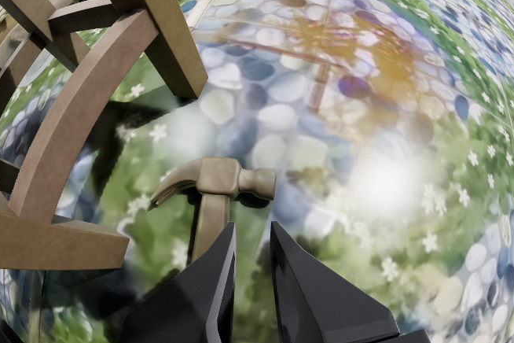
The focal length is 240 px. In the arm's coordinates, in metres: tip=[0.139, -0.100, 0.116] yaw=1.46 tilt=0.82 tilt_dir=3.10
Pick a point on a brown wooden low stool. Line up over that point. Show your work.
Brown wooden low stool: pixel (156, 7)
Spot straight below the gripper: (259, 239)
Gap right in the picture ≈ -0.072 m
Gap up in the picture ≈ 0.159 m
Picture right, in the arm's axes = (cos(yaw), sin(yaw)) = (cos(1.46), sin(1.46)) = (0.111, 0.994)
Picture up, in the arm's axes = (-sin(yaw), cos(yaw)) = (-0.994, 0.111)
Move = gap right × picture right + gap up × picture up = -0.072 × (0.111, 0.994) + 0.159 × (-0.994, 0.111) = (-0.166, -0.054) m
Goal = tip + move = (0.139, -0.100) + (-0.166, -0.054) = (-0.027, -0.154) m
Distance to move = √((-0.166)² + (-0.054)²) = 0.175 m
Lined up already (within 0.02 m)? 0.175 ≥ 0.02, so no
